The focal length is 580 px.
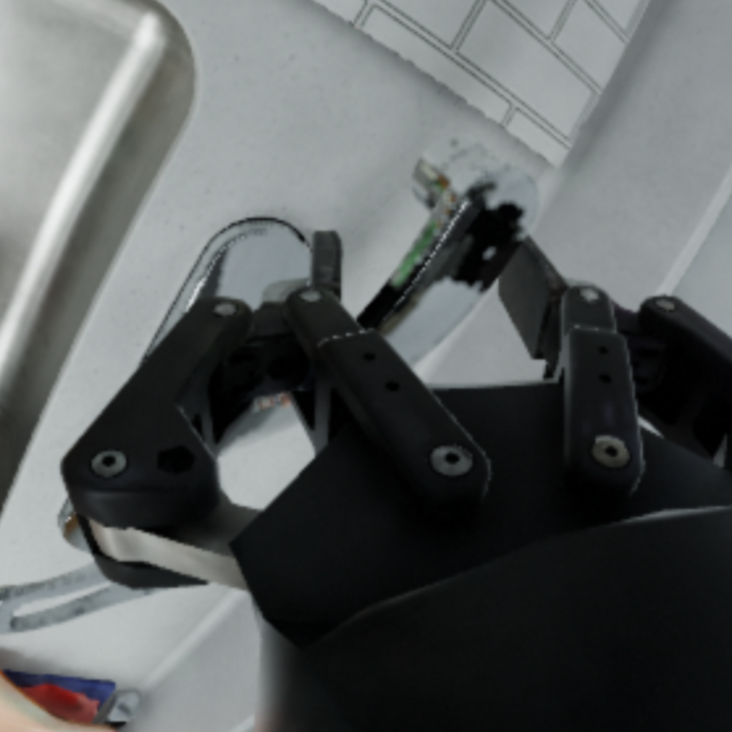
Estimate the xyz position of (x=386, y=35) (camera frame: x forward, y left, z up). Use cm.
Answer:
(22.4, -1.2, 14.2)

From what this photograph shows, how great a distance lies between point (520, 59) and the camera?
258 millimetres

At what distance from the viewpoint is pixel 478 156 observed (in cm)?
12.3

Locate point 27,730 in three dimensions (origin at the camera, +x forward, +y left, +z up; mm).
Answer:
(413, 288, -365)

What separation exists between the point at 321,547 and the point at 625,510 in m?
0.045

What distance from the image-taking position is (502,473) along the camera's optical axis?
8.8 cm

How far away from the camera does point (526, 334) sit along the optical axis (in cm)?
15.5

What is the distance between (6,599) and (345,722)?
162mm

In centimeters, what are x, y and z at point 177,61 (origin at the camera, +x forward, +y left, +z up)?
(31.1, 11.7, 18.6)

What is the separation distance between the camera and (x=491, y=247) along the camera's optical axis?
12.5 centimetres

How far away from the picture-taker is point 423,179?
0.428 ft

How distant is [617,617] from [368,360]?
0.068 m

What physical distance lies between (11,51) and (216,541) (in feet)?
1.158

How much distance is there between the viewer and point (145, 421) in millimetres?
88

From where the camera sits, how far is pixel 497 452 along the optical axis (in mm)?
92

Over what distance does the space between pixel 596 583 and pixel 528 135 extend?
290mm

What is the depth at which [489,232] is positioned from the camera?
4.79 inches

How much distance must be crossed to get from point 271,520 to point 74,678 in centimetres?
55.3
